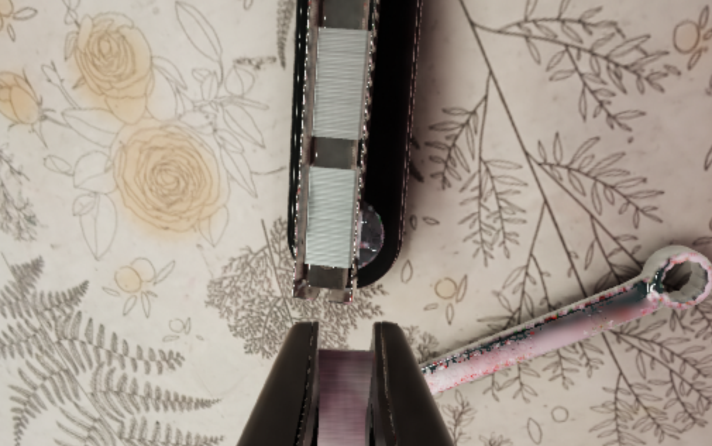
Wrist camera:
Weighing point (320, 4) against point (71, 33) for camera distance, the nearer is point (320, 4).
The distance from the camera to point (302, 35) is 16.8 centimeters.
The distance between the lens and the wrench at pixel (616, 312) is 18.5 centimeters.
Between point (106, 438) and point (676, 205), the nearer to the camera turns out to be point (676, 205).
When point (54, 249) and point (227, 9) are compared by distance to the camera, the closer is point (227, 9).
